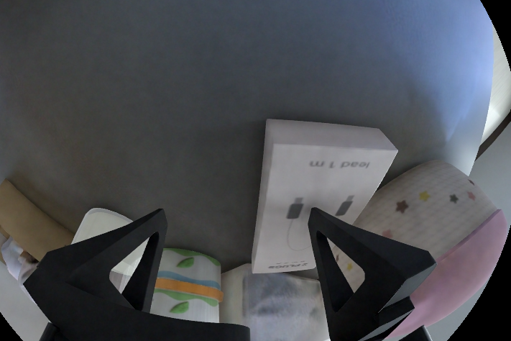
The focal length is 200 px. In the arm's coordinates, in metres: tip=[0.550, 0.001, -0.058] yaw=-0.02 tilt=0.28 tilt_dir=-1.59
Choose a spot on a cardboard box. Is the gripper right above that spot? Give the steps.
Cardboard box: pixel (25, 220)
Going straight down, the gripper lands at: (237, 187)
Offset right in the image ≈ -0.311 m
Offset up in the image ≈ -0.072 m
Image right, in the arm's axes = (cos(yaw), sin(yaw)) = (cos(-0.02), sin(-0.02)) = (1.000, -0.020)
Image up, in the arm's axes = (-sin(yaw), cos(yaw)) = (0.020, 1.000)
Move = offset right × image right + offset up × image up = -0.311 × (1.000, -0.020) + (-0.072) × (0.020, 1.000) = (-0.312, -0.066) m
New position = tip + move = (0.550, 0.001) + (-0.312, -0.066) = (0.238, -0.065) m
Distance to move = √((-0.312)² + (-0.066)²) = 0.319 m
Lined up (within 0.02 m)? 0.319 ≥ 0.02, so no
